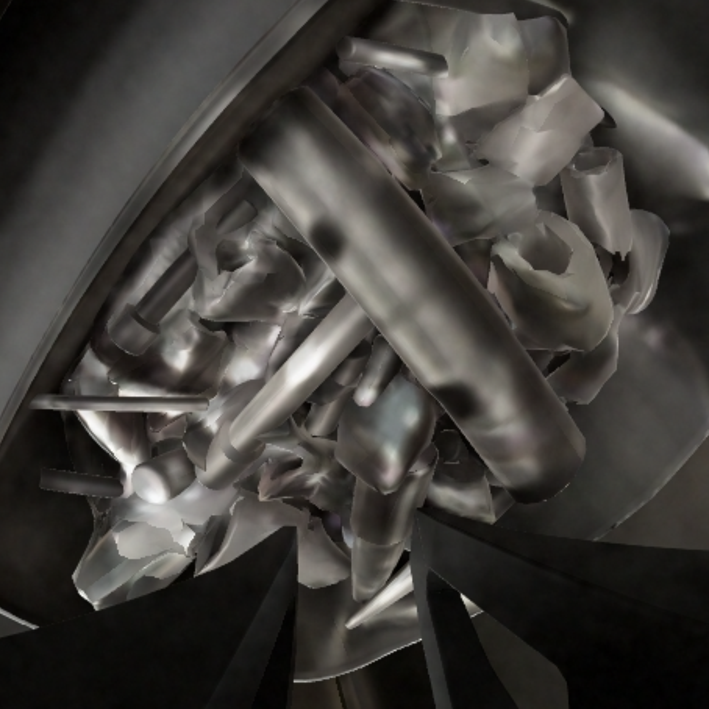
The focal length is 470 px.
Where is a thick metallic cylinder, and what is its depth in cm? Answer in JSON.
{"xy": [375, 220], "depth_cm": 6.2}
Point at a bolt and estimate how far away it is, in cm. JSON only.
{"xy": [149, 313], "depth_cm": 8.2}
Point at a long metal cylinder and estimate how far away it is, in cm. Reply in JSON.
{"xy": [239, 447], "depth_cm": 8.2}
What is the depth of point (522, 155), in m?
0.069
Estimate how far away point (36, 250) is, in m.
0.086
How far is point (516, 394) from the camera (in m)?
0.061
